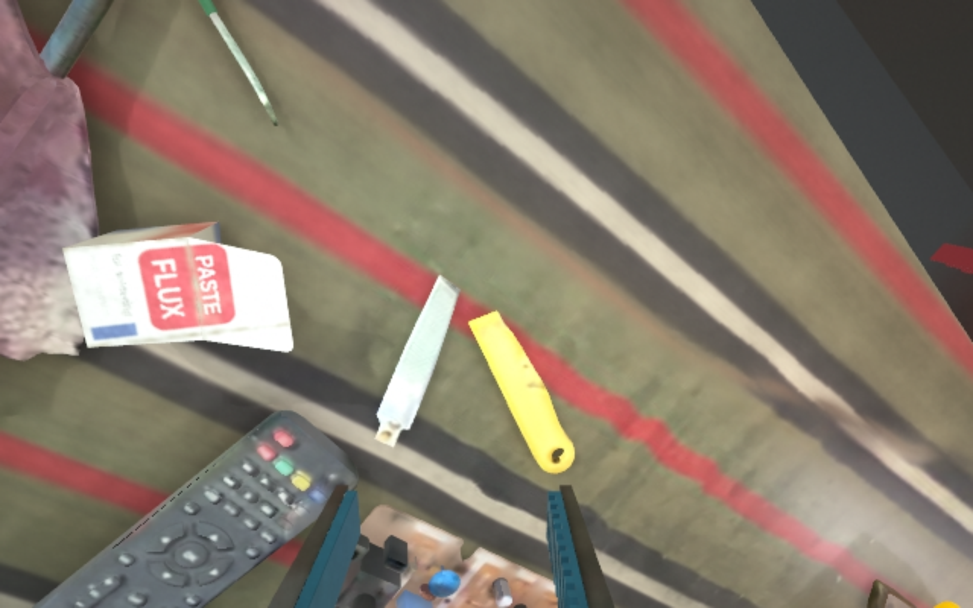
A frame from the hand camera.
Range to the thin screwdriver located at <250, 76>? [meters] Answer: 0.158 metres.
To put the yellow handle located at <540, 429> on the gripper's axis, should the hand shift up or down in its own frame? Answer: Down.
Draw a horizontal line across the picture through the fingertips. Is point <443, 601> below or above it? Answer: Below.
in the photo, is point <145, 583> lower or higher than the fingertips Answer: Lower.
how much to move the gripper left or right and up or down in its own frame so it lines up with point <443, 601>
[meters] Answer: Left: 0.012 metres and down: 0.108 metres.
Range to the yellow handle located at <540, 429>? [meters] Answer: 0.223 metres.
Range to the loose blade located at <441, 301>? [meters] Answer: 0.197 metres.
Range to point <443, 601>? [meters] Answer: 0.247 metres.
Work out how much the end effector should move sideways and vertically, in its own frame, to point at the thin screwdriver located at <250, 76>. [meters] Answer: Left: 0.066 metres and up: 0.129 metres.
